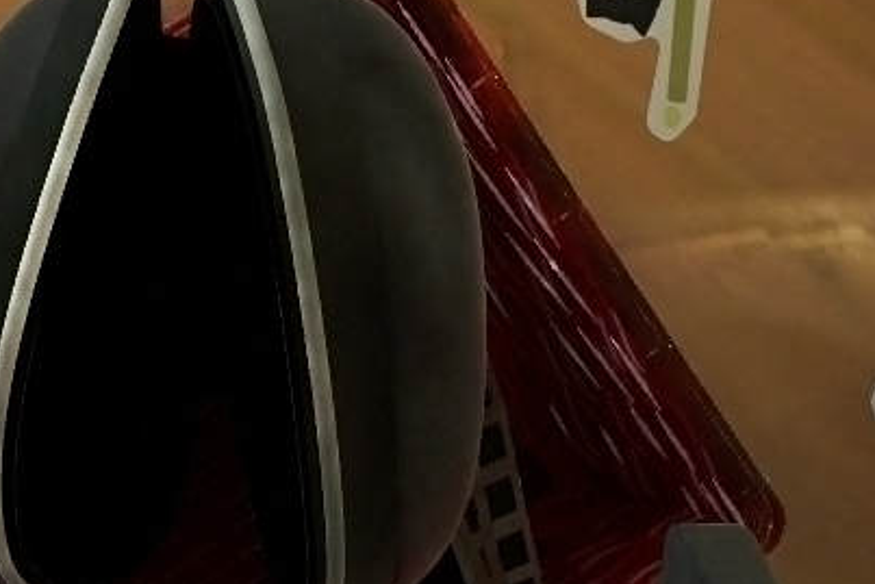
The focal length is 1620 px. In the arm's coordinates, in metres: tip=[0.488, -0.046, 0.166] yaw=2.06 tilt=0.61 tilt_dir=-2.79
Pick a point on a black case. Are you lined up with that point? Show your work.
Black case: pixel (146, 163)
Where the gripper would land if it went straight down: (110, 486)
Error right in the image ≈ -0.001 m
Error up in the image ≈ 0.048 m
Image right, in the arm's axes = (cos(yaw), sin(yaw)) = (cos(2.06), sin(2.06)) = (-0.470, 0.883)
Image up, in the arm's axes = (-sin(yaw), cos(yaw)) = (-0.883, -0.470)
Move = error right × image right + error up × image up = -0.001 × (-0.470, 0.883) + 0.048 × (-0.883, -0.470) = (-0.042, -0.023) m
Goal = tip + move = (0.488, -0.046) + (-0.042, -0.023) = (0.446, -0.069) m
Distance to move = √((-0.042)² + (-0.023)²) = 0.048 m
Lined up (within 0.02 m)? 0.048 ≥ 0.02, so no
